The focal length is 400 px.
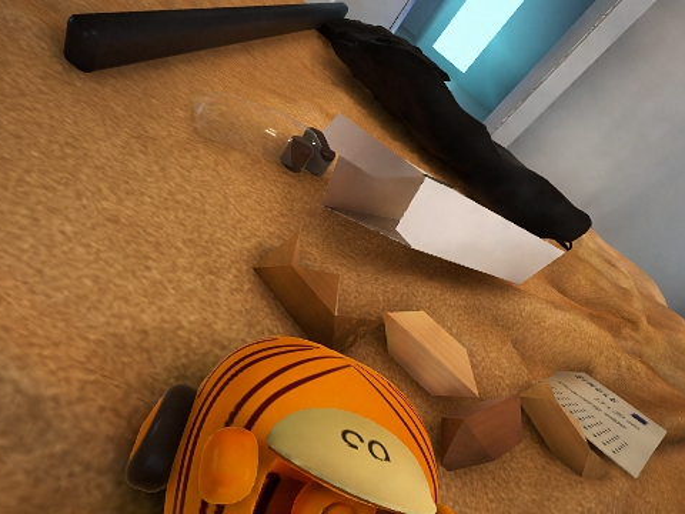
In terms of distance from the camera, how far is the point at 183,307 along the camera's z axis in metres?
0.164

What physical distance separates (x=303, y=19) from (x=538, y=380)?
0.409m

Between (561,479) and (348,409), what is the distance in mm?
174

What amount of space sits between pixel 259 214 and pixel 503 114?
1697 millimetres

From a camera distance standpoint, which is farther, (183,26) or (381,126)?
(381,126)

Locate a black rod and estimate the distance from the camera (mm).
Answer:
(160, 32), 241 mm

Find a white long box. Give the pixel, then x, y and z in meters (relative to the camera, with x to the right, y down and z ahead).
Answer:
(388, 180), at (0.031, -0.049, 0.257)

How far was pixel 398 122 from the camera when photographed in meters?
0.460

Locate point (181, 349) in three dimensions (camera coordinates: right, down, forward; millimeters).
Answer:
(-60, 35, 155)

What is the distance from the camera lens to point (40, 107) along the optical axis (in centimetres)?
18.6

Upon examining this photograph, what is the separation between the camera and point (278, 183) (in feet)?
0.829

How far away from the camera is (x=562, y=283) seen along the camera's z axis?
43.7 centimetres

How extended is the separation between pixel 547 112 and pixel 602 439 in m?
1.647

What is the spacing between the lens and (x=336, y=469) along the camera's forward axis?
0.089 meters

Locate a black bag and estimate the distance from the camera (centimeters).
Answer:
[445, 130], 38.7 centimeters

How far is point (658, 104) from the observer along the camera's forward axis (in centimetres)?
149.9

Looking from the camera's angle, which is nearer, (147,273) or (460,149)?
(147,273)

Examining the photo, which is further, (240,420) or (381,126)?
(381,126)

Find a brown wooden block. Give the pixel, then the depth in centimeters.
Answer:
(547,420), 23.3 centimeters

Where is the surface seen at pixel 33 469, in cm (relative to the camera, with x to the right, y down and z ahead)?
(-8.4, 5.8, 11.4)

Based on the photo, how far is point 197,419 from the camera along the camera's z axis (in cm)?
10.7
